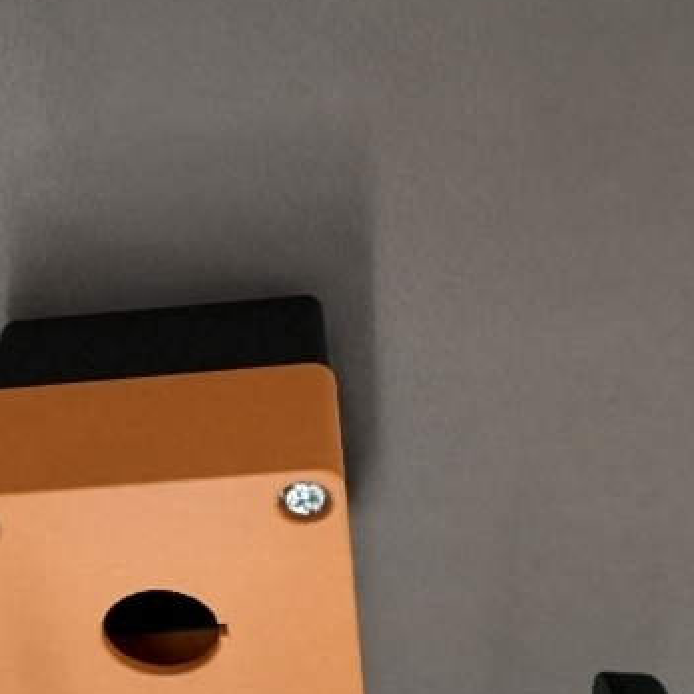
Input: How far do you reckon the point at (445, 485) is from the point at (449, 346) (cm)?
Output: 4.1 centimeters
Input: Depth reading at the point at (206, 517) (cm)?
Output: 19.5 centimeters
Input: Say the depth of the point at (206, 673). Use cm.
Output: 21.7 centimeters
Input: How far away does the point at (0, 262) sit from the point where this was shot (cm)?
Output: 23.4 centimeters
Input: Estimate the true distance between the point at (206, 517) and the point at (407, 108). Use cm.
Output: 8.9 centimeters
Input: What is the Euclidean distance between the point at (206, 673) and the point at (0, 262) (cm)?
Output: 9.5 centimeters
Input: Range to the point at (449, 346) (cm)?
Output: 25.4 centimeters
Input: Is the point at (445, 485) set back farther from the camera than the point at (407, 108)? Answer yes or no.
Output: yes
